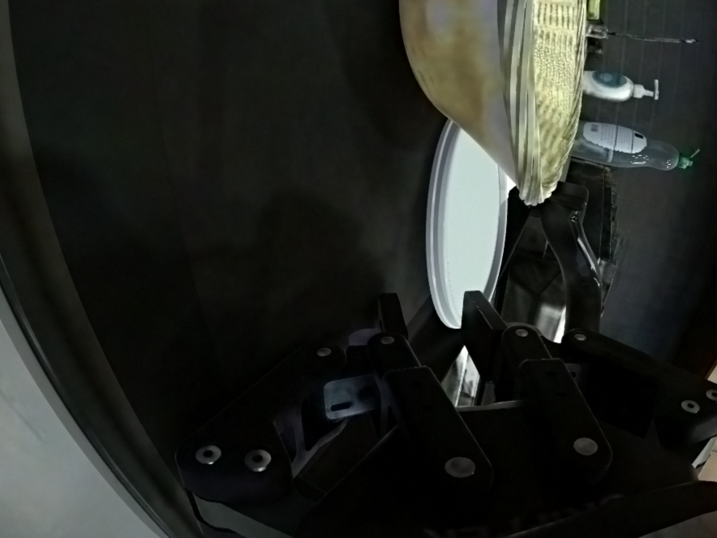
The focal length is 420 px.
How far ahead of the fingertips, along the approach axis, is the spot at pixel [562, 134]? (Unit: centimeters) 7.4cm
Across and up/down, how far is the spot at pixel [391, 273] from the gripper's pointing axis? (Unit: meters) Left 0.015m / up 0.014m
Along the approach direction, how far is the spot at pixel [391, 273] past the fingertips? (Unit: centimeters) 1.1cm
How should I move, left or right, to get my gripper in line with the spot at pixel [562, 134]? Right
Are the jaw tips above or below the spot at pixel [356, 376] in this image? Above
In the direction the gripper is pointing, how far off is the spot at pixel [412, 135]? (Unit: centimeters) 1.3cm
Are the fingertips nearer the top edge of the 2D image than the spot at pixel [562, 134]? No
